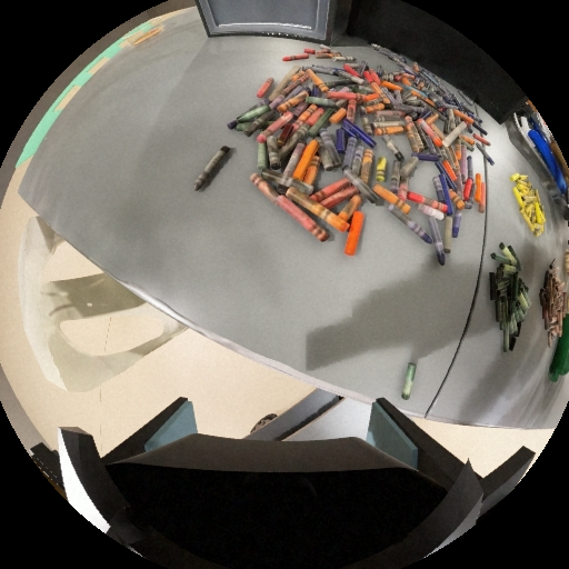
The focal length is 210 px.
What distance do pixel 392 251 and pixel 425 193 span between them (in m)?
0.08

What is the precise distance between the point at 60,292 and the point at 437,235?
1.976ft

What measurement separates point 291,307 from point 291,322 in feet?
0.04

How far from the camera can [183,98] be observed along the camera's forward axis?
0.17 metres

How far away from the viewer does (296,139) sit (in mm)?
158

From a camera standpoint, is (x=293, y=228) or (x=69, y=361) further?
(x=69, y=361)

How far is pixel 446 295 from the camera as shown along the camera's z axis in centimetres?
15.8

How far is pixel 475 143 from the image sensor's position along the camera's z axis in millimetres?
165

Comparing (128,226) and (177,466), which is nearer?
(177,466)

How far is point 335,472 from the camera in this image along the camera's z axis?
1.9 centimetres

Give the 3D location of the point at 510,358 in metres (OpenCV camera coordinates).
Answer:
(0.302, 0.099, 0.152)

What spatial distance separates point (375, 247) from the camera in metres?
0.16

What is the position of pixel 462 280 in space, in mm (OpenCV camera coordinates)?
(177, -4, 158)

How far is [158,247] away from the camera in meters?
0.16

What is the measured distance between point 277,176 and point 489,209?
258 millimetres

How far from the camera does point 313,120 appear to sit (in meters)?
0.16

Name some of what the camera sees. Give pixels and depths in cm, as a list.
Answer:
- red crayon (443,209): 15.4 cm
- pale plastic chair (70,376): 21.1 cm
- orange crayon (376,189): 15.6 cm

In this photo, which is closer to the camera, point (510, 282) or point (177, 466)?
point (177, 466)
